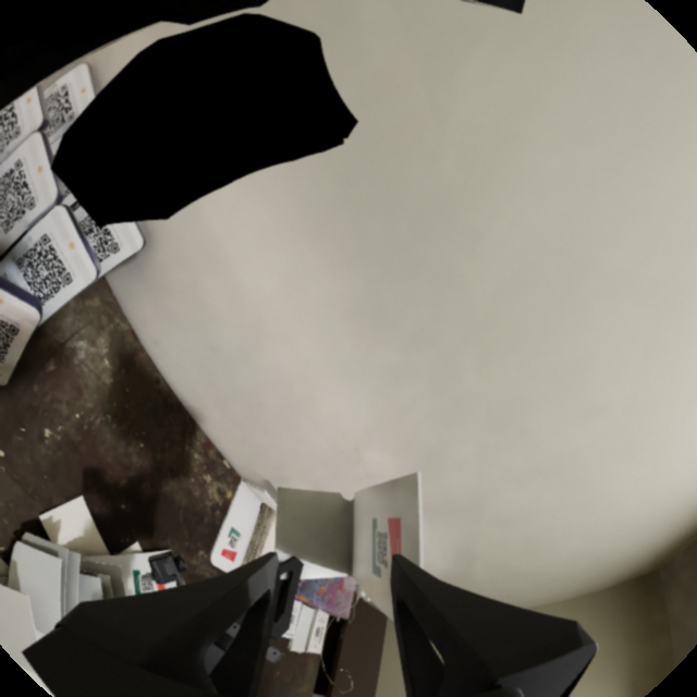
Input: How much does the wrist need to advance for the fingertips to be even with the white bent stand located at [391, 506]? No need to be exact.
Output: 10 centimeters
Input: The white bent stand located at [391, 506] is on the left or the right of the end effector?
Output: right
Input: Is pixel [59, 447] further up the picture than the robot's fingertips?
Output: yes
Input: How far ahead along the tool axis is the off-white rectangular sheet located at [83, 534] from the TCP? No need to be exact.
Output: 18 centimeters
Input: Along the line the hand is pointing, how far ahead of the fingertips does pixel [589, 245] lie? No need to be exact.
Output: 17 centimeters
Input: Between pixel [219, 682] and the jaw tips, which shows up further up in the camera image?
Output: the jaw tips
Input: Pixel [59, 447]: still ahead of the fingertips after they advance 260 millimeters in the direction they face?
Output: no
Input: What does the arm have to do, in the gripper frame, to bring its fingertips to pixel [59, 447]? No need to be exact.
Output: 38 centimeters to the left, 5 centimeters down, 19 centimeters forward
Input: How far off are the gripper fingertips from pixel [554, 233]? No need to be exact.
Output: 35 centimeters
